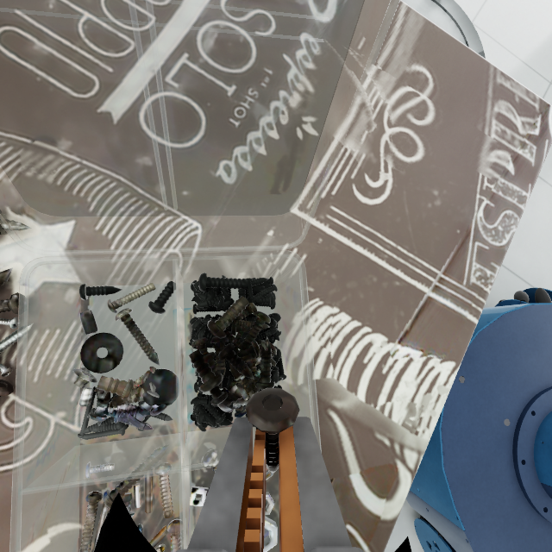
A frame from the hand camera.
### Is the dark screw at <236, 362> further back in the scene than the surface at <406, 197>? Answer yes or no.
no

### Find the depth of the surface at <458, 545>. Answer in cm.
about 65.1 centimetres

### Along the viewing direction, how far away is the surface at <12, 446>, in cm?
about 12.7 centimetres

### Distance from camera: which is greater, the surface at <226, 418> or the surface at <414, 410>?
the surface at <414, 410>

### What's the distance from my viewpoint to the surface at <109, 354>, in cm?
about 13.4 centimetres

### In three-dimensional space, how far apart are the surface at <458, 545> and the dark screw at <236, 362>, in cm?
about 77.6 centimetres

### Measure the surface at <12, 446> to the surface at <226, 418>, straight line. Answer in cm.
about 7.6 centimetres

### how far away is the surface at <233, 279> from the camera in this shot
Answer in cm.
about 13.4 centimetres

